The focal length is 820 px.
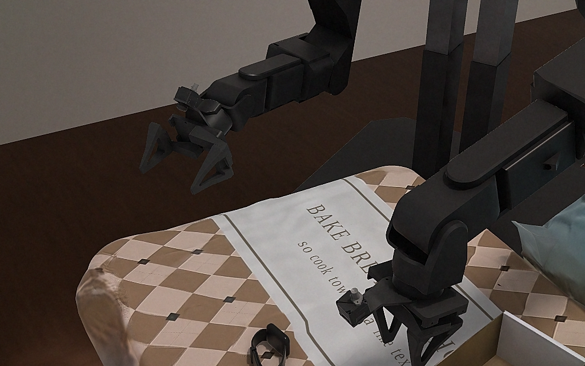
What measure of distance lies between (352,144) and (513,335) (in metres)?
0.957

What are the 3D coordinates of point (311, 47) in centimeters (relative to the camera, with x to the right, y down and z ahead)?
(3.6, -25.3, 153.6)

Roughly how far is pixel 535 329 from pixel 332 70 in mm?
706

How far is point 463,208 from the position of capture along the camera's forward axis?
2.754ft

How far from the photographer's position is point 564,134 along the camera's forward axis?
87.8 centimetres

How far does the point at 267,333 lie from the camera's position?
3.500ft

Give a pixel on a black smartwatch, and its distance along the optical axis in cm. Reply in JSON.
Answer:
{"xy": [283, 340], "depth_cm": 104.2}

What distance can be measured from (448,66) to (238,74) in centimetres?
41.4

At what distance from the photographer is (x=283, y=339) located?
1042mm

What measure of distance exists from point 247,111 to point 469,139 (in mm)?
474

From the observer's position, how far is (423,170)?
1.668 m

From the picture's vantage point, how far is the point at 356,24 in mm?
1541

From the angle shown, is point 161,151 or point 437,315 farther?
point 161,151

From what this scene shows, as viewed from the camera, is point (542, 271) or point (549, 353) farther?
point (542, 271)

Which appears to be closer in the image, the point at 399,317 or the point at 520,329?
the point at 399,317

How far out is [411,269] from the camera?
2.823 feet

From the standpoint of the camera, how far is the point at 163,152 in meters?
1.338

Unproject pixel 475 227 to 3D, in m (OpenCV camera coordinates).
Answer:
(0.193, 0.047, 0.868)
